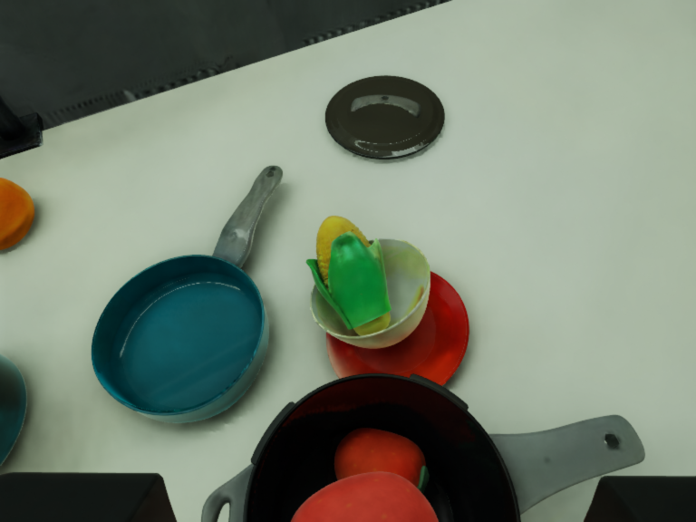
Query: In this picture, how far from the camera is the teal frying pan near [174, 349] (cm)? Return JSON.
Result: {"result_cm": 31.0}
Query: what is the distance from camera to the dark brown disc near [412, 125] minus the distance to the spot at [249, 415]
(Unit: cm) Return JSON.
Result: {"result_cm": 11.3}
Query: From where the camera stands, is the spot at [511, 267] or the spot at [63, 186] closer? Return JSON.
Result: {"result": "spot at [511, 267]"}
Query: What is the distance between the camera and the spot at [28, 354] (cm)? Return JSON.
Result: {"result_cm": 31.7}
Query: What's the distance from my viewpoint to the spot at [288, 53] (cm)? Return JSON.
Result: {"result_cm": 48.2}
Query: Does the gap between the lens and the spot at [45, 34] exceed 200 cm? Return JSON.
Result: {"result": false}
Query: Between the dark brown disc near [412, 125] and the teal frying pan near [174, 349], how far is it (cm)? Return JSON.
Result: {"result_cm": 27.5}
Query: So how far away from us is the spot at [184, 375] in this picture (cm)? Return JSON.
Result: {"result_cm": 30.0}
